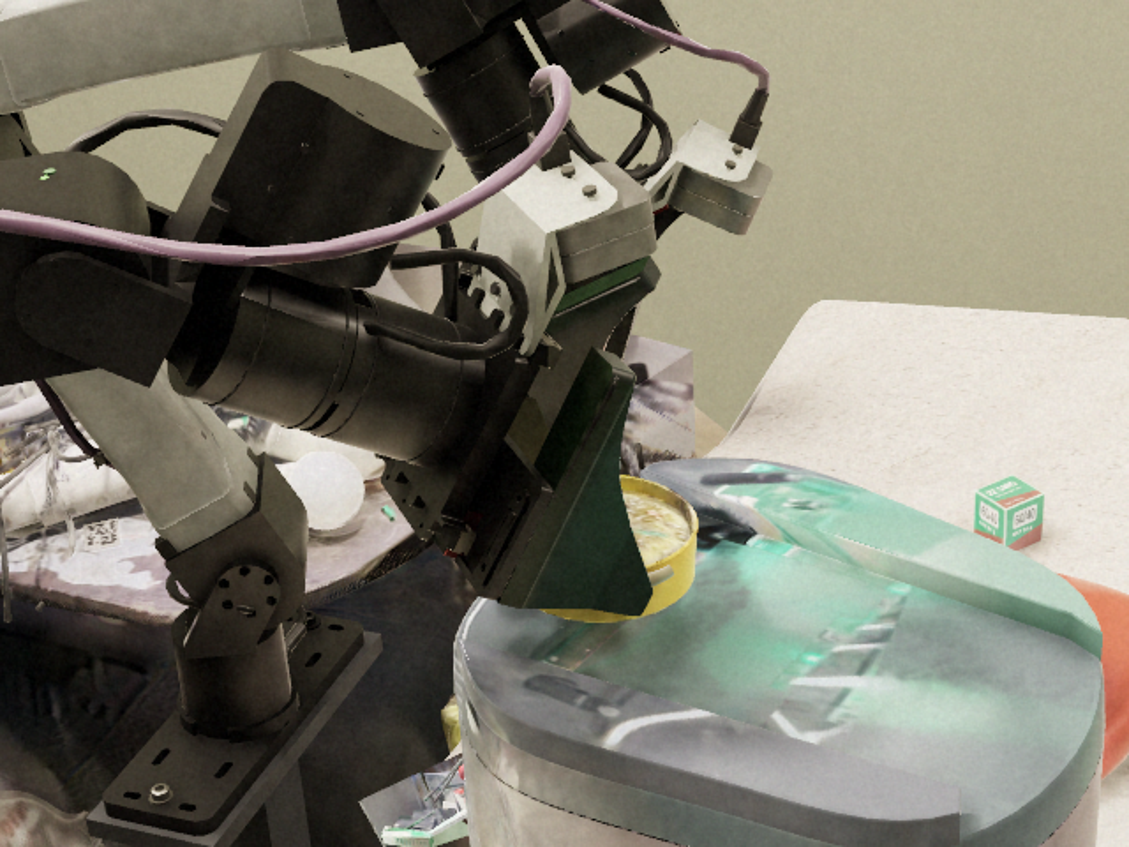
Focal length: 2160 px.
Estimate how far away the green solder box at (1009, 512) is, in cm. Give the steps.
Physical size: about 4.4 cm
Edge pixels: (973, 512), (1043, 512)
Size in the image = 1043 - 973 = 70 px
Depth = focal length * physical size / size in the image = 2160 * 4.4 / 70 = 135.8 cm
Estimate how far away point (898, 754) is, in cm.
82.9
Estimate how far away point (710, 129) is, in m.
1.08
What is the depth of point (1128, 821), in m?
1.15
